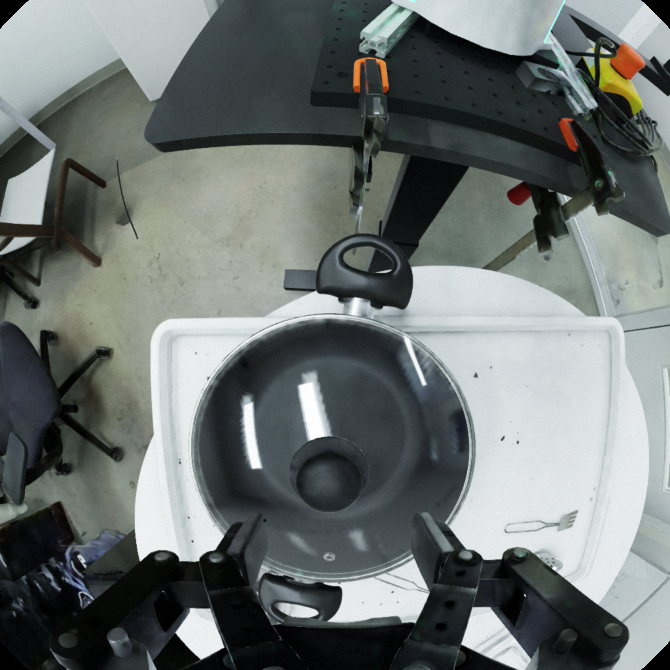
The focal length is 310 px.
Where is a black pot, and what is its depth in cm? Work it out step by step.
Location: (332, 281)
Endpoints: (318, 266), (413, 283)
Size in pixels = √((413 − 318)² + (283 − 266)²) = 97 px
Real size ≈ 8.1 cm
Distance from the camera = focal length × real size ÷ size in pixels = 310 × 8.1 ÷ 97 = 25.9 cm
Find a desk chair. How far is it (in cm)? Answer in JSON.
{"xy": [29, 385], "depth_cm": 66.6}
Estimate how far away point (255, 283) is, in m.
1.08
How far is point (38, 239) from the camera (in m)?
1.10
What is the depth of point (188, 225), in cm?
110.3
